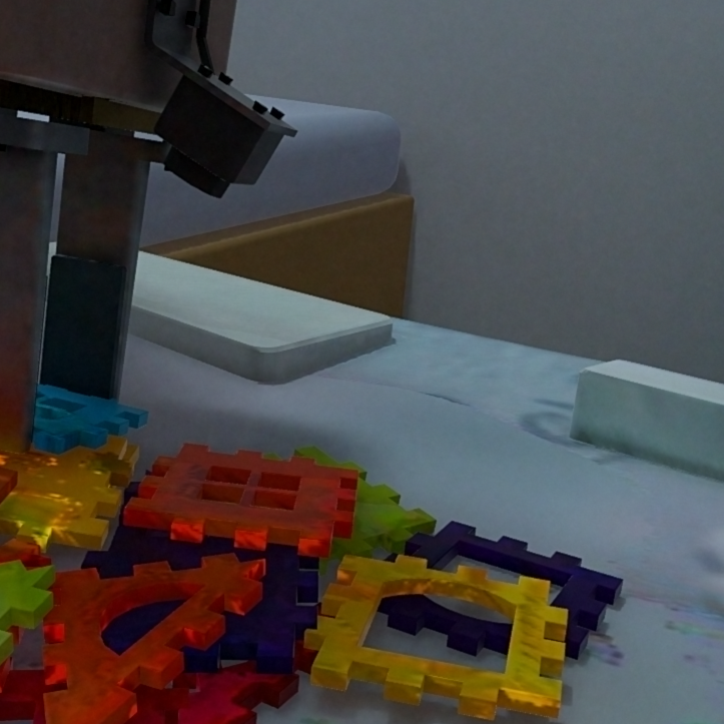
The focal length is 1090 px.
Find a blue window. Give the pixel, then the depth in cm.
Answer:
(79, 413), 29.6 cm

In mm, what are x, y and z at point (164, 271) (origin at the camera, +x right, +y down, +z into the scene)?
(-88, -40, 494)

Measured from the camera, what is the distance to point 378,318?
0.448 metres

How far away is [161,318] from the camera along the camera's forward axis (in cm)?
41.4

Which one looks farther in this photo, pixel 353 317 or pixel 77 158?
pixel 353 317

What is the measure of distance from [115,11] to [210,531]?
118mm

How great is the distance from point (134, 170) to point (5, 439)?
86mm

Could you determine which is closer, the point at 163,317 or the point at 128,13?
the point at 128,13

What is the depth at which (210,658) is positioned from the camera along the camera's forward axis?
0.666 feet

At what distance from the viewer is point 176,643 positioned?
0.666 ft

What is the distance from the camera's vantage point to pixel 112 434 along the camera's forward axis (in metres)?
0.294

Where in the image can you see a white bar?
(612, 413)

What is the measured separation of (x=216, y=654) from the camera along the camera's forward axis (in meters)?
0.203

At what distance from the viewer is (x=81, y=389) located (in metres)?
0.318

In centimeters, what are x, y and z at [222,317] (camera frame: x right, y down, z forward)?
(-5.3, -1.7, 42.0)

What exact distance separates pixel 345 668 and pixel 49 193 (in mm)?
131

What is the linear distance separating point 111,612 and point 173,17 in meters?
0.147

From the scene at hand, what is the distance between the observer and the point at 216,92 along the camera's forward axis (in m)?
0.263

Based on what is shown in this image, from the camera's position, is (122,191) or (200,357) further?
(200,357)
